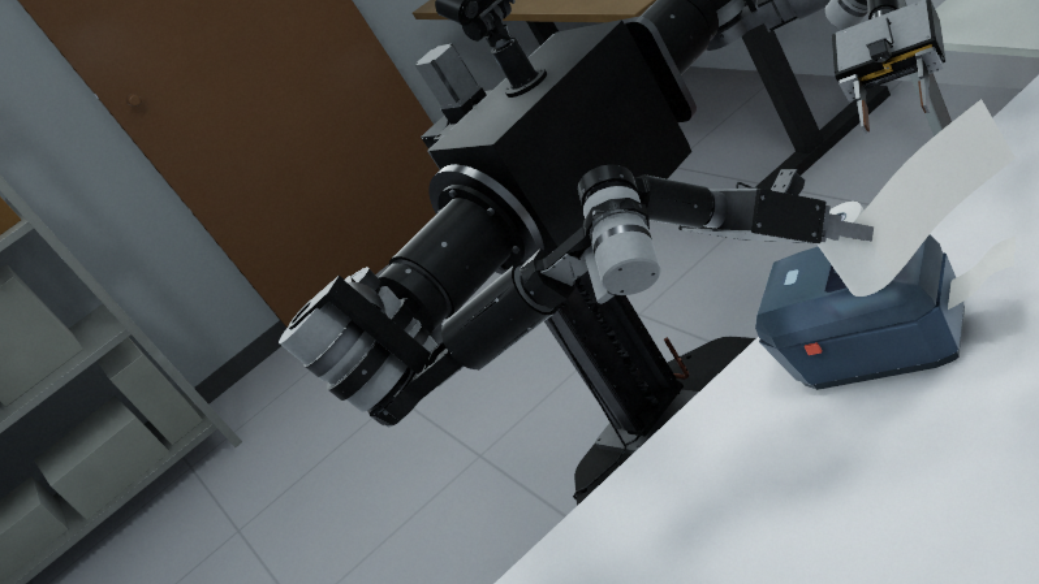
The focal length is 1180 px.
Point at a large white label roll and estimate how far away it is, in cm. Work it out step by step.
Position in the image: (895, 204)
Edge pixels: (833, 266), (1004, 140)
Apparent span = sqrt((1004 - 833)^2 + (266 - 140)^2) = 212 px
True span ≈ 24.4 cm
Depth = focal length * true span / apparent span = 1180 * 24.4 / 212 = 135.8 cm
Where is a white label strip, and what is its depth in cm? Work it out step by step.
Position in the image: (968, 284)
Edge pixels: (949, 294), (1015, 246)
Apparent span = sqrt((1015 - 949)^2 + (294 - 246)^2) = 82 px
True span ≈ 10.3 cm
Depth = focal length * true span / apparent span = 1180 * 10.3 / 82 = 148.2 cm
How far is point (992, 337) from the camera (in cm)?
144.3
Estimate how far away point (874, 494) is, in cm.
133.0
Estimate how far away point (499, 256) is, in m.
1.73
